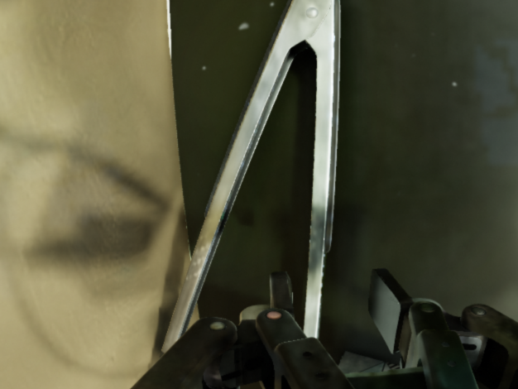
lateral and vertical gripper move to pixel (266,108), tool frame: Left: 2.6 centimeters, then up: 7.9 centimeters
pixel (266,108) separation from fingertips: 9.0 centimeters
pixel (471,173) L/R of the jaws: Right
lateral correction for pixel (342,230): Right
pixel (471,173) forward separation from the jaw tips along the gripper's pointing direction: 0.7 centimeters
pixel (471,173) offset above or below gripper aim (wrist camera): Up: 5.3 centimeters
